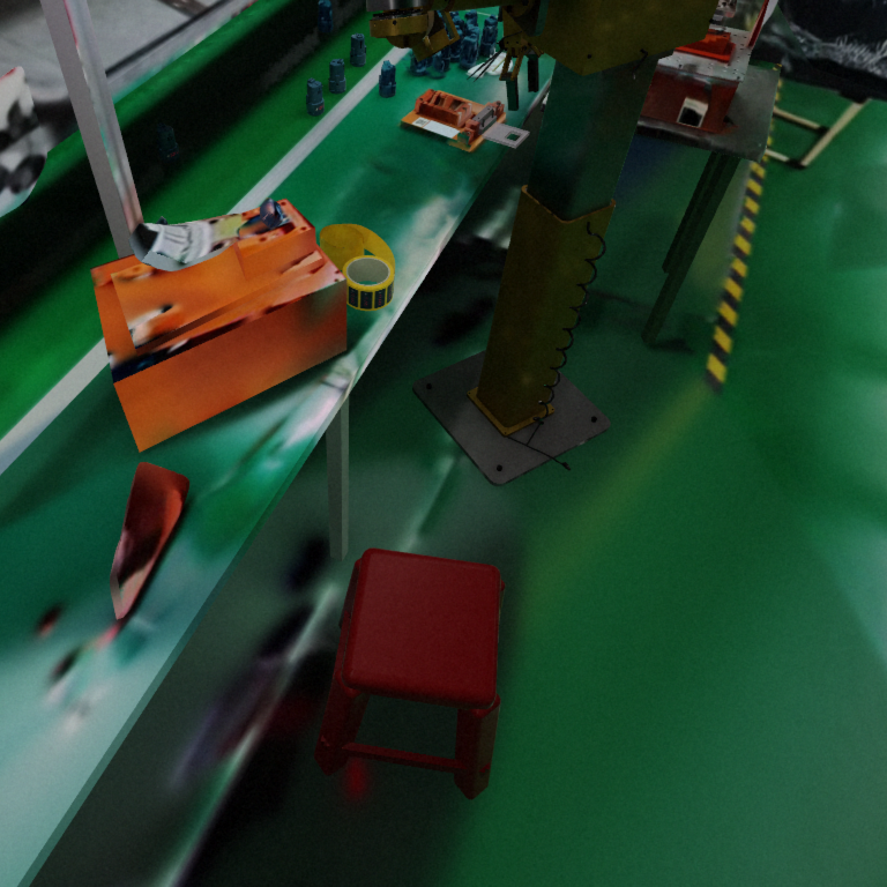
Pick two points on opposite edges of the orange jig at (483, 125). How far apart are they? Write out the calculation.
Real span ≈ 29.6 cm
Endpoints: (410, 112), (528, 134)
Span in the image = sqrt((528 - 410)^2 + (134 - 112)^2) = 120 px
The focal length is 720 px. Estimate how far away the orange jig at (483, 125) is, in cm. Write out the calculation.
Depth = focal length * real span / span in the image = 720 * 29.6 / 120 = 177.6 cm
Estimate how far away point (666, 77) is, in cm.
181.1
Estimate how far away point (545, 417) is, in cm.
205.2
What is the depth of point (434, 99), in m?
1.796
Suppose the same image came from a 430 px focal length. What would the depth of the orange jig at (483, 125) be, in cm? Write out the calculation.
Depth = focal length * real span / span in the image = 430 * 29.6 / 120 = 106.1 cm
